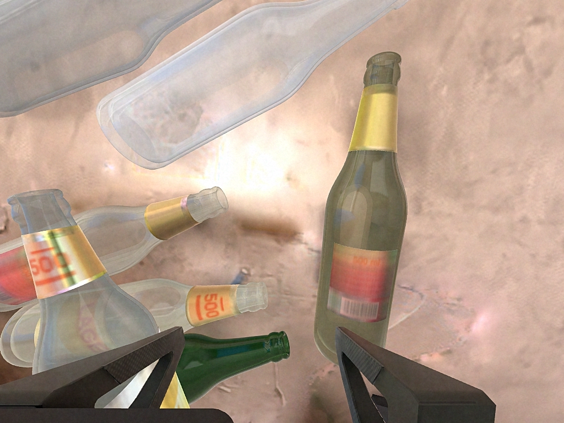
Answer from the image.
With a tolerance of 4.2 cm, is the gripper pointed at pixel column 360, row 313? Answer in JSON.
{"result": false}
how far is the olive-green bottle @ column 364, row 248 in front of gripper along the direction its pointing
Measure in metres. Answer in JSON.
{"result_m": 0.047}
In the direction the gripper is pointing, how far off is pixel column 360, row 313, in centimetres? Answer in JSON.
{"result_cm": 5.1}
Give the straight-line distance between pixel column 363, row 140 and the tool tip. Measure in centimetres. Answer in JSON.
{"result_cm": 16.6}
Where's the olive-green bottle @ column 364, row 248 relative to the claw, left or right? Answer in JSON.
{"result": "right"}
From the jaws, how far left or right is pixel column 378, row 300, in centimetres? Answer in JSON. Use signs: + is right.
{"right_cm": 9.5}
